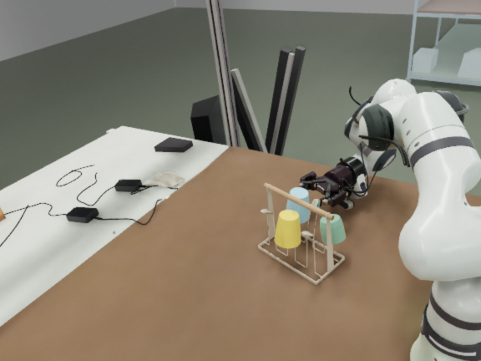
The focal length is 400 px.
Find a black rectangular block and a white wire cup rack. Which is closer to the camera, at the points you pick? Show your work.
Black rectangular block: at (181, 148), depth ≈ 173.3 cm
White wire cup rack: at (270, 188), depth ≈ 111.7 cm
Compare the depths: 111.7 < 173.3
Closer: white wire cup rack
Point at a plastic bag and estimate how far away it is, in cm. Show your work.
Location: (174, 178)
Opposite edges: (148, 179), (184, 179)
Span in pixels = 184 − 148 = 36 px
True span ≈ 14.0 cm
Depth = focal length × true span ÷ span in pixels = 400 × 14.0 ÷ 36 = 155.6 cm
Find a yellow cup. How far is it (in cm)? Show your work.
Location: (287, 229)
Opposite edges: (287, 209), (287, 248)
Span in pixels = 248 − 209 = 39 px
True span ≈ 10.1 cm
Depth = focal length × true span ÷ span in pixels = 400 × 10.1 ÷ 39 = 103.6 cm
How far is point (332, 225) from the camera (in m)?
1.065
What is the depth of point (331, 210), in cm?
133.0
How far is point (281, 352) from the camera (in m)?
0.909
